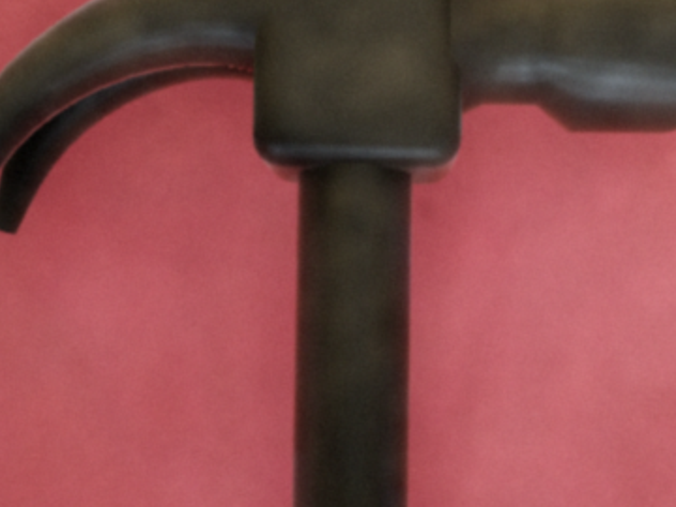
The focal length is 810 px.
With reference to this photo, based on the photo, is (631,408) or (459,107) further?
(631,408)

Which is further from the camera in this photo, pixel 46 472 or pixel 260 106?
pixel 46 472

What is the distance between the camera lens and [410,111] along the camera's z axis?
89mm

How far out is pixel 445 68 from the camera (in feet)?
0.293

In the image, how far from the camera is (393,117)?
8.9 centimetres

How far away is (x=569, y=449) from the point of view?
11.9 centimetres

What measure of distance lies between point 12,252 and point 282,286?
0.041m

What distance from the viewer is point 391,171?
0.305 ft

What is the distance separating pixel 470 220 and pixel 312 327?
1.52 inches

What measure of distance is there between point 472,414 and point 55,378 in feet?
0.205

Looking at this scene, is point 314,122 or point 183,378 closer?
point 314,122

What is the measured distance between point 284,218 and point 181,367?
2.7cm

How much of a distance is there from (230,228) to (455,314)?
36 millimetres

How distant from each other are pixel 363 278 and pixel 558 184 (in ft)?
0.144

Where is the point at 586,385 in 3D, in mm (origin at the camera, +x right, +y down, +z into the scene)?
(37, 20, 119)

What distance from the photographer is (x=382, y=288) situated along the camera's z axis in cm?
9.1

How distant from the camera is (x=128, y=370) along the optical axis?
0.121 m

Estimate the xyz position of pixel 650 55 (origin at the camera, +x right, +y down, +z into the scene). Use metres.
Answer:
(0.034, -0.022, 0.087)

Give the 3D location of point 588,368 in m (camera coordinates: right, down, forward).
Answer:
(0.038, 0.017, 0.119)

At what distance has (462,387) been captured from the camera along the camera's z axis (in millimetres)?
119

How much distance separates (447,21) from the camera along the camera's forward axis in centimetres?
9.0
